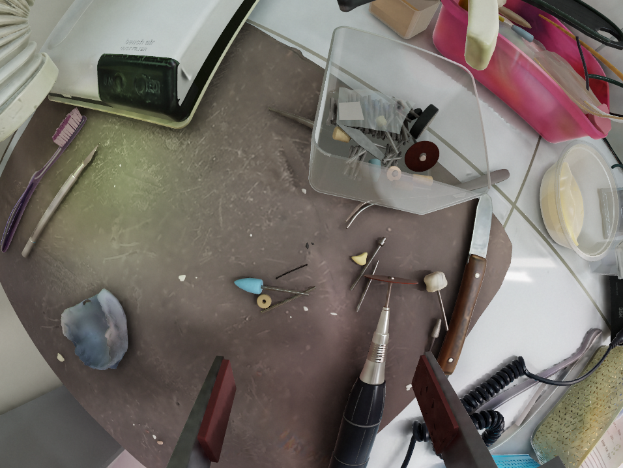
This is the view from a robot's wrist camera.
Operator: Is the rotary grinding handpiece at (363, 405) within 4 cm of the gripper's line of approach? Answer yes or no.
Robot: No.
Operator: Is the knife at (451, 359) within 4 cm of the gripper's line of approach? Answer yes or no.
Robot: No.
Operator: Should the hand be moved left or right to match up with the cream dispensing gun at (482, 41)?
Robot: right
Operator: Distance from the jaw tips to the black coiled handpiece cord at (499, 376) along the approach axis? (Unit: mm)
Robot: 35
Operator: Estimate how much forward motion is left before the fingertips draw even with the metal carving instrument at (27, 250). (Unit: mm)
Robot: 80
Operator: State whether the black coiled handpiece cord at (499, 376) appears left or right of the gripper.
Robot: right
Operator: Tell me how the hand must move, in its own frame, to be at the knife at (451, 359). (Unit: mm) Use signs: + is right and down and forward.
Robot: [94, 41, 41]
